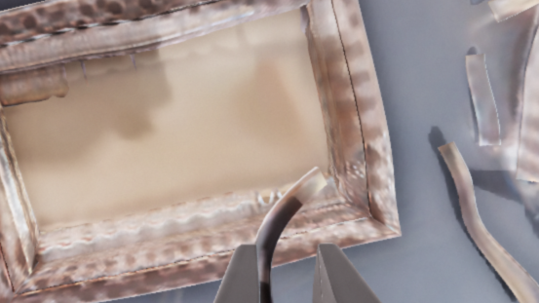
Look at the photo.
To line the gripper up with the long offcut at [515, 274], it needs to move 2in to the right.
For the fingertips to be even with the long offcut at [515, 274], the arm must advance 1in.
